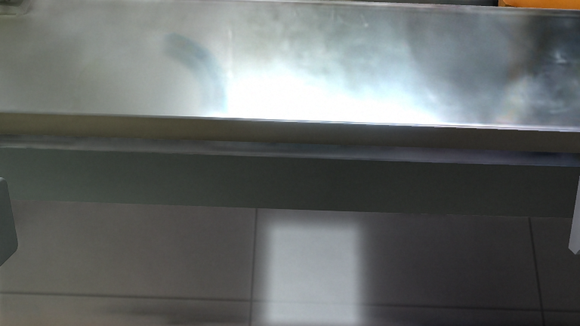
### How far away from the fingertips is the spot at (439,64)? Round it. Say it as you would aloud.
Sixteen inches.

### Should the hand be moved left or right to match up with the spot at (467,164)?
Right.

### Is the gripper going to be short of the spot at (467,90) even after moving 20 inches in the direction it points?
No.

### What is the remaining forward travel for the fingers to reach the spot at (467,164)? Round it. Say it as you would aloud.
Fifteen inches.

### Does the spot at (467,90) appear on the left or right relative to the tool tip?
Right.

